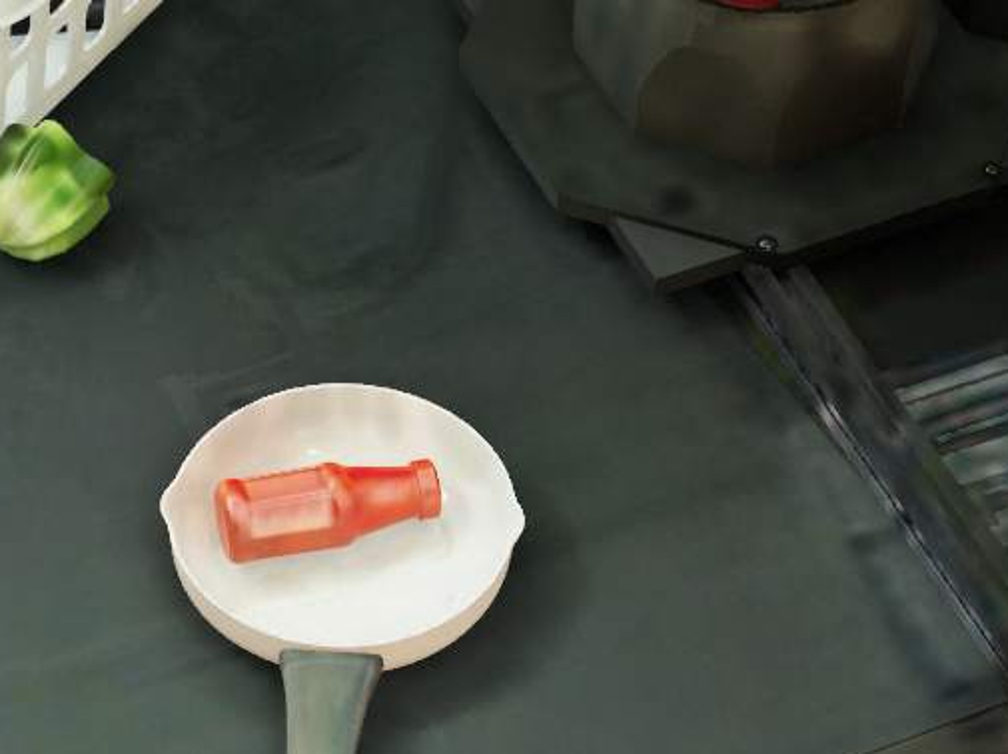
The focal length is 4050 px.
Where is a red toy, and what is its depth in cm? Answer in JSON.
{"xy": [296, 527], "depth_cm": 135.5}
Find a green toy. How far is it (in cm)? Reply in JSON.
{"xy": [68, 186], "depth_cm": 145.1}
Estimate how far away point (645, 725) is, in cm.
133.5
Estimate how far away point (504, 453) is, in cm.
141.3
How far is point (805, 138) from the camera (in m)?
1.461
